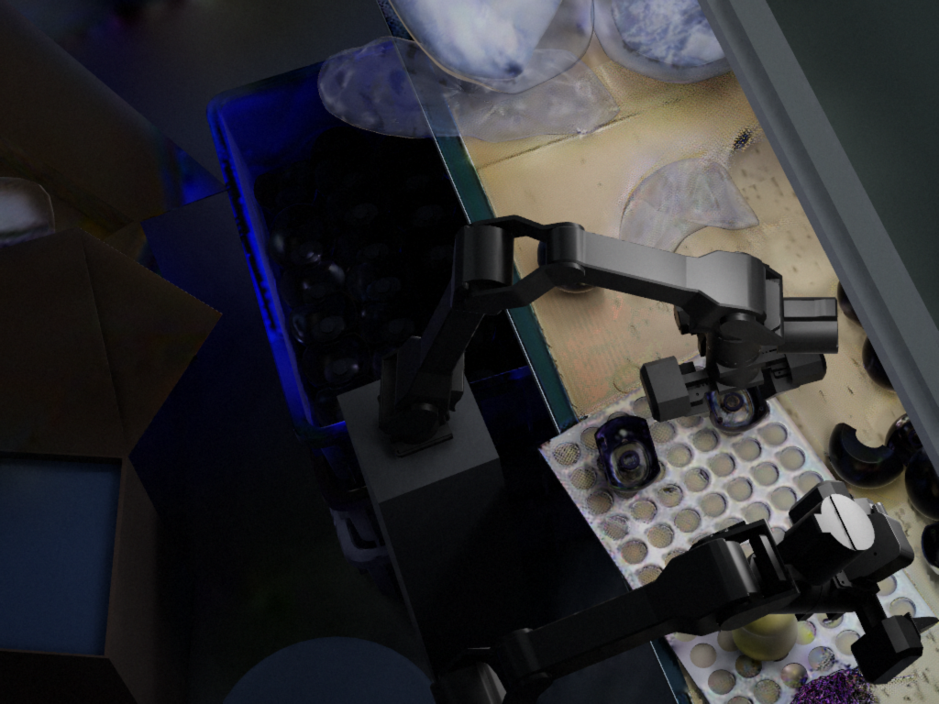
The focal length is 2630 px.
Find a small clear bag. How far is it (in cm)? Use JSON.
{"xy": [678, 188], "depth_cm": 292.0}
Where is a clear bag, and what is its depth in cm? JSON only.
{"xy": [387, 102], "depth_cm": 303.8}
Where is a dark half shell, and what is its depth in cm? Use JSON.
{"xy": [637, 459], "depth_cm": 279.6}
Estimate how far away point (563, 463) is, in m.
2.83
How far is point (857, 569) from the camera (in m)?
2.34
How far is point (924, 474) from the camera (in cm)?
271.7
